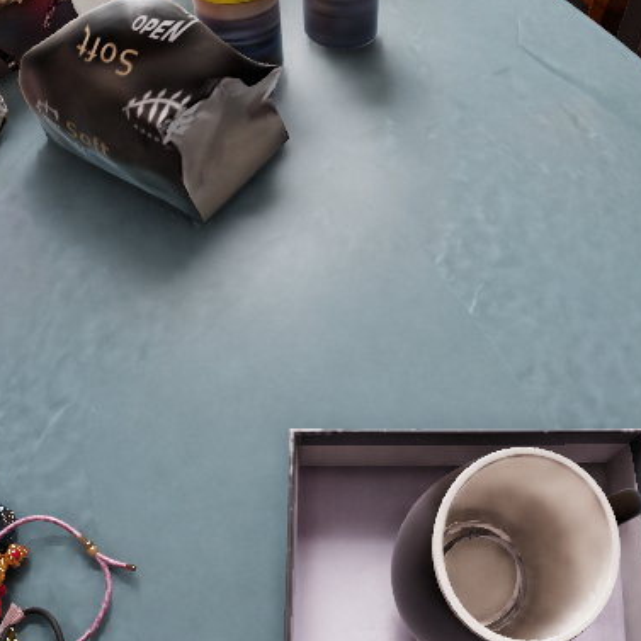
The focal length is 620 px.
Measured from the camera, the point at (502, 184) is 15.3 inches away.
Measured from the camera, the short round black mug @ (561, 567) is 9.7 inches away.
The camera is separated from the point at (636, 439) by 10.4 inches.
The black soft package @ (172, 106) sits 12.6 inches from the camera.
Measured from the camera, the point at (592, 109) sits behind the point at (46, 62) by 4.2 inches.
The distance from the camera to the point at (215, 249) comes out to 13.9 inches.
